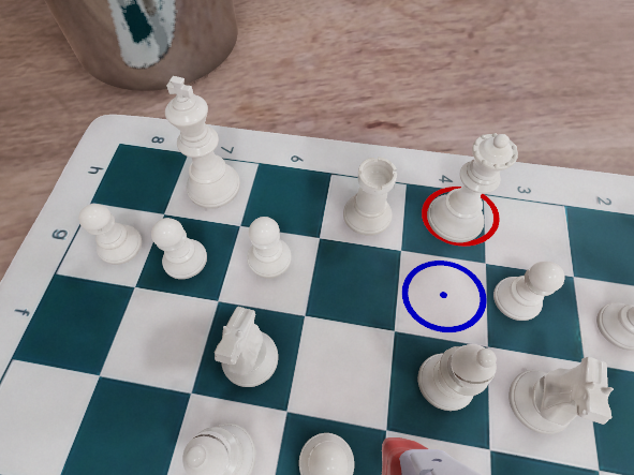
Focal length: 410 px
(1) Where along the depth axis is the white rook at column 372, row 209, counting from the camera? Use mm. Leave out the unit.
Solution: 182
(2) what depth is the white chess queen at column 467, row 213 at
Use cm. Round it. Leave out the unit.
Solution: 18
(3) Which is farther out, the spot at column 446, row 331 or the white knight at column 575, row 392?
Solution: spot at column 446, row 331
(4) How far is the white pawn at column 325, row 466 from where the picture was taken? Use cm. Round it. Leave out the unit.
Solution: 12
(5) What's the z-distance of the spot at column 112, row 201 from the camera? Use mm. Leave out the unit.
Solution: 201
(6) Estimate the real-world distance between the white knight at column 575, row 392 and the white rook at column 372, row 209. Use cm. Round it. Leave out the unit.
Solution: 10
